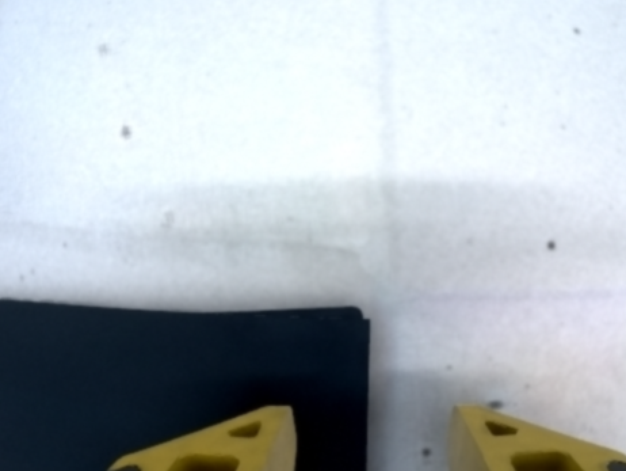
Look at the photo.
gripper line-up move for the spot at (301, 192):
1.8 cm to the left; 3.4 cm up.
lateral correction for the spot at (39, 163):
Left.
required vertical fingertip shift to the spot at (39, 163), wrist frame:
4.6 cm up.
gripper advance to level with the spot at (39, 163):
5.4 cm.
